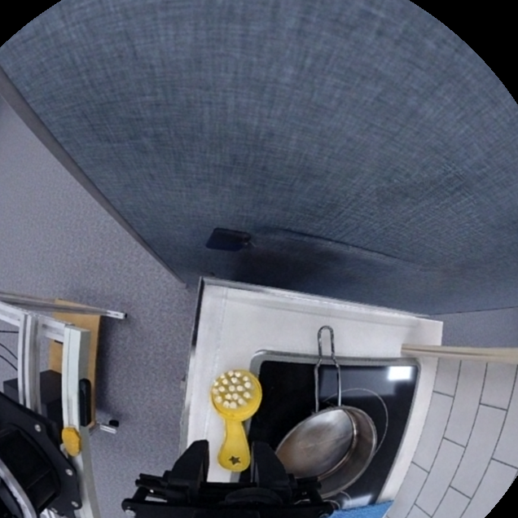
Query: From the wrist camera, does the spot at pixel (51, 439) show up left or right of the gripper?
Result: left
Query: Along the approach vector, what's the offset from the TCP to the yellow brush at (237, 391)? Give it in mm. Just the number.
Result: 31
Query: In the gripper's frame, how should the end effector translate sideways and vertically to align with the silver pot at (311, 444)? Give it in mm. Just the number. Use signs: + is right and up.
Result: (73, -22)
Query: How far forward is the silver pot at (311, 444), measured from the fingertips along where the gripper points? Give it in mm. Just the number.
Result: 40
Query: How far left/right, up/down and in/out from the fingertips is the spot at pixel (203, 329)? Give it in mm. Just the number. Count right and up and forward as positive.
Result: (-22, 87, 40)
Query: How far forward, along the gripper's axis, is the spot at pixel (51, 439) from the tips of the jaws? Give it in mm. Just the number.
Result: 18
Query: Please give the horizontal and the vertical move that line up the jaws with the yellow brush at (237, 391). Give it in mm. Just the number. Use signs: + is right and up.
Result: (6, 39)
